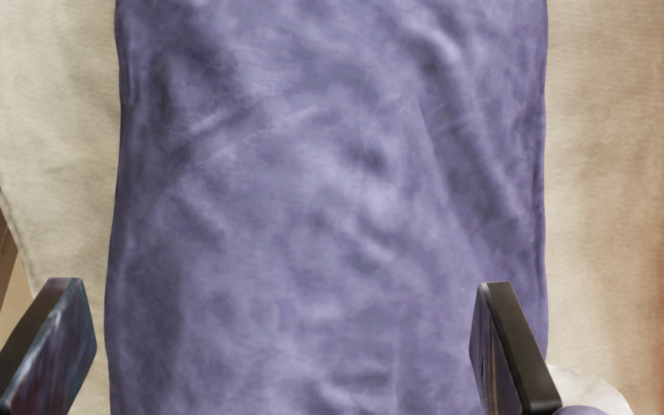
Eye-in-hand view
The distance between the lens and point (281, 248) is 20.7 cm.
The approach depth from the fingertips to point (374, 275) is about 4.3 cm.
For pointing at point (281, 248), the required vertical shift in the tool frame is down.
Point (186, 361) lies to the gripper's left.
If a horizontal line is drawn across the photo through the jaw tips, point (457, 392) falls below it.
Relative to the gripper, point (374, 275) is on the right.
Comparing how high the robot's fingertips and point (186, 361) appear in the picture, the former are higher.
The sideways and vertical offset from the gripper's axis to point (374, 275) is 2.5 cm right and 3.0 cm down.
